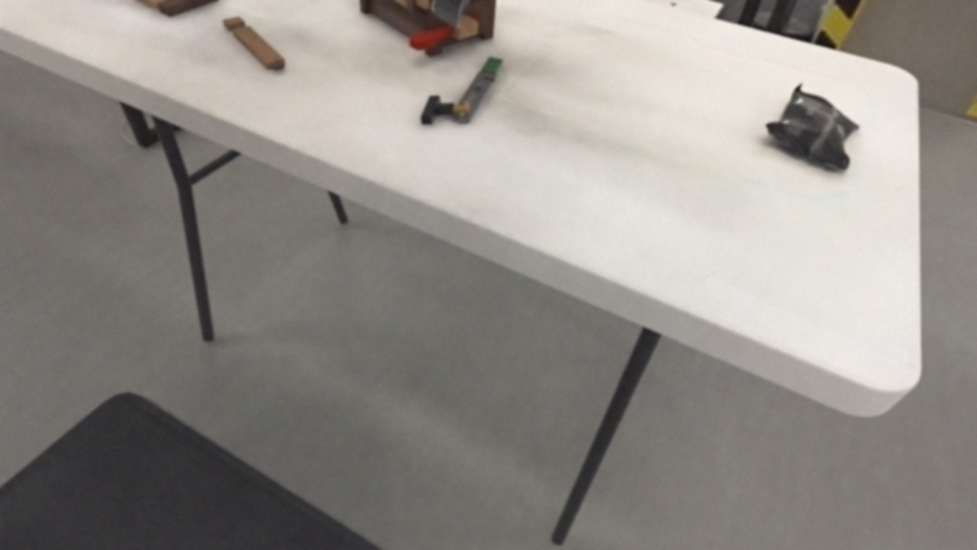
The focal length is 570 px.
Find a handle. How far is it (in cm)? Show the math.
Pixel: (435, 102)
Edges: (422, 110), (469, 110)
Apparent span = 469 - 422 = 47 px
True span ≈ 4.9 cm
Depth = focal length · true span / apparent span = 570 · 4.9 / 47 = 59.4 cm
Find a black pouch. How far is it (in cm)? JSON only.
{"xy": [810, 125], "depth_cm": 60.1}
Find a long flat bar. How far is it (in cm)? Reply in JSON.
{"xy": [491, 69], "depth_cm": 66.9}
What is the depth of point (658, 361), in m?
1.340
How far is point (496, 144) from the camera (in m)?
0.581
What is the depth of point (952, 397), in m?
1.332
